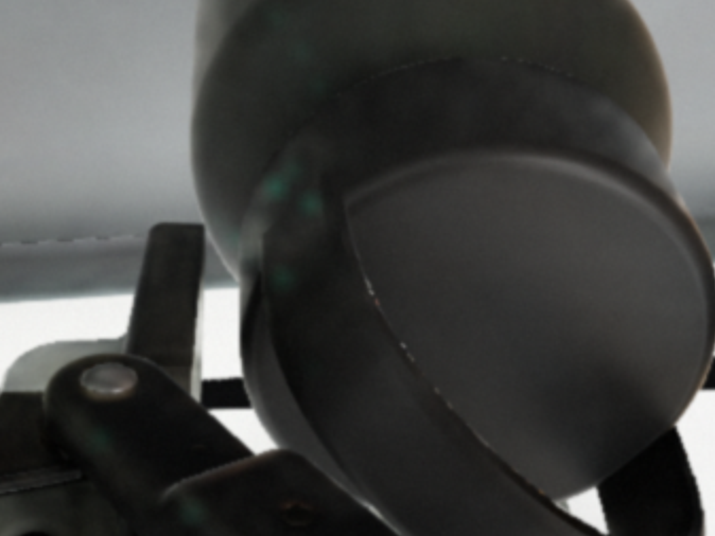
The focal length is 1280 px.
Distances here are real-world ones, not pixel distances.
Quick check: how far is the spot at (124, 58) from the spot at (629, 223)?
0.273 m
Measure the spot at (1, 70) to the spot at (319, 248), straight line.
0.281 m
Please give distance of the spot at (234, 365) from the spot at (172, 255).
0.329 m
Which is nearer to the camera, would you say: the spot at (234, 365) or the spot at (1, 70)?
the spot at (1, 70)
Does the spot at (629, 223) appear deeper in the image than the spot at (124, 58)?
no
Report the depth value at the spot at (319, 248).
0.140 m
